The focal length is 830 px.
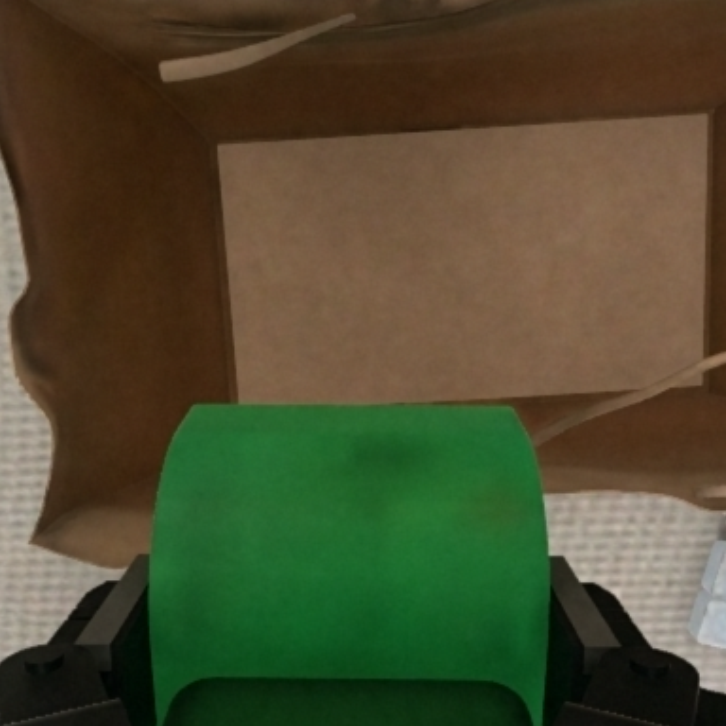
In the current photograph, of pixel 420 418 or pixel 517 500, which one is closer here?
pixel 517 500

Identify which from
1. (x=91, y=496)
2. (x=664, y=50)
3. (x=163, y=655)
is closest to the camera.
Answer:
(x=163, y=655)

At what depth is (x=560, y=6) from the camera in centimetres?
26.1

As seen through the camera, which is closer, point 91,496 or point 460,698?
point 460,698

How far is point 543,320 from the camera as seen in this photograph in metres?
0.48

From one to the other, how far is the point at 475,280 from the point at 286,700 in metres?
0.37

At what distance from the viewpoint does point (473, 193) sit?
46.6cm

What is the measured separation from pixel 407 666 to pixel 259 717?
0.079 feet

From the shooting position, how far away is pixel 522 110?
1.431ft

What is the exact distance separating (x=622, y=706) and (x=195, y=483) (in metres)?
0.07

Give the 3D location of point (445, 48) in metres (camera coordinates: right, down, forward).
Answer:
(0.028, -0.108, 0.293)

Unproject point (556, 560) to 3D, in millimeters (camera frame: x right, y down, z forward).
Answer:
(33, 34, 143)

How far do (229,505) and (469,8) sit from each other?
0.16 metres

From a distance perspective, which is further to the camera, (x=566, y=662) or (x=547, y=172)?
(x=547, y=172)

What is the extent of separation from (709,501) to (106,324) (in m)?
0.20

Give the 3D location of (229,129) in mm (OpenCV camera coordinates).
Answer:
(-69, -120, 437)

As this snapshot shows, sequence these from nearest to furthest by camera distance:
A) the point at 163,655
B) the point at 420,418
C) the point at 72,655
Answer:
the point at 72,655 < the point at 163,655 < the point at 420,418

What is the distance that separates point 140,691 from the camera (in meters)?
0.12

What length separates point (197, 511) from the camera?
130 millimetres

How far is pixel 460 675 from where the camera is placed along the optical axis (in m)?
0.13

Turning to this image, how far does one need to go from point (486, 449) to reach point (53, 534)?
0.502 feet

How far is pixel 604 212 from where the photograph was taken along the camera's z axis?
46.8 centimetres

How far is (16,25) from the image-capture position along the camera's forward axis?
0.760ft
